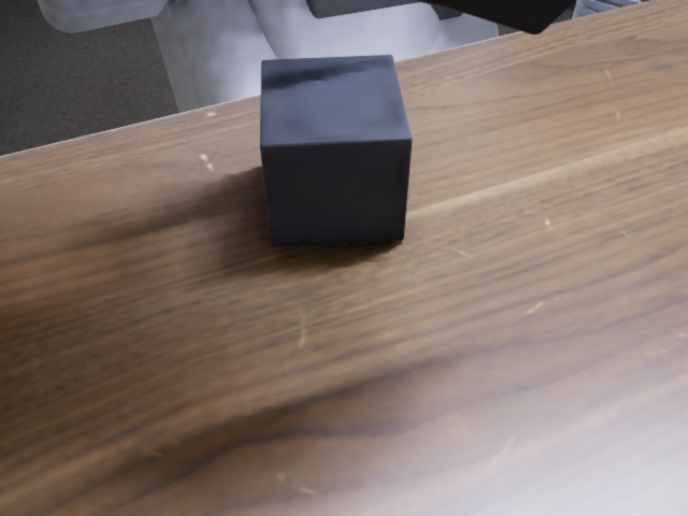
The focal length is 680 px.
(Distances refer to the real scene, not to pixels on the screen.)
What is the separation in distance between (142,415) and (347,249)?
3.85 inches

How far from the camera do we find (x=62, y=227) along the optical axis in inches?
10.86

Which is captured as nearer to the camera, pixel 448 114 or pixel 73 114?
pixel 448 114

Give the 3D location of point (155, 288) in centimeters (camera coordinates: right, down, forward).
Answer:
(-7.0, 1.1, 25.3)

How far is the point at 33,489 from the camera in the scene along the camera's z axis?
0.200 meters

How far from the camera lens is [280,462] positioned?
20.6 cm

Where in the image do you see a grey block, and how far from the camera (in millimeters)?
(331, 172), 241 millimeters

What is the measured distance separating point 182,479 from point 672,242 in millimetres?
202

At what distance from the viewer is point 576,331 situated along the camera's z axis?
9.40 inches

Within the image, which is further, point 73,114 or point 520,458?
point 73,114

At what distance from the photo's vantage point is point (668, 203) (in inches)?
11.18

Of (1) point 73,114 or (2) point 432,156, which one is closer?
(2) point 432,156

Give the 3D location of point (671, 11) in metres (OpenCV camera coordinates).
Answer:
(0.191, -0.144, 0.398)

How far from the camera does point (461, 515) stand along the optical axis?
0.638 ft

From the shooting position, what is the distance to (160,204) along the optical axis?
0.285m

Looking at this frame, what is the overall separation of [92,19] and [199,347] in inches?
18.20

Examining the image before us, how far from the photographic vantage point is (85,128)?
1777mm

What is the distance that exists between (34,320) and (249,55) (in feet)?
1.316
